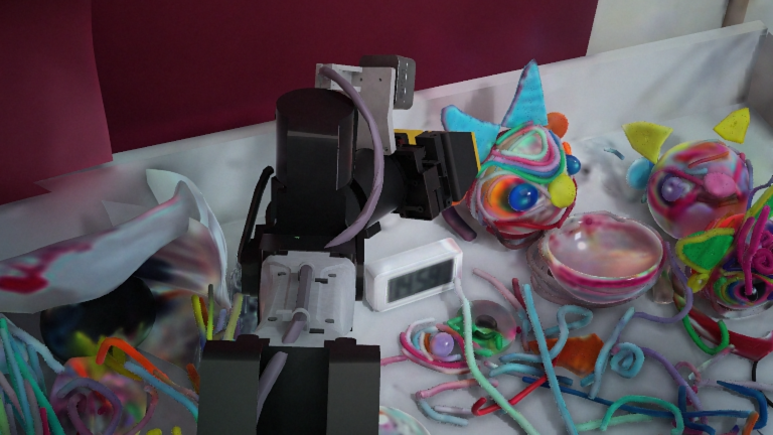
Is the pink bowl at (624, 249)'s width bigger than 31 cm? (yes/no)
no
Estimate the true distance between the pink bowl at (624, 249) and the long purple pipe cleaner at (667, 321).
8.5 cm
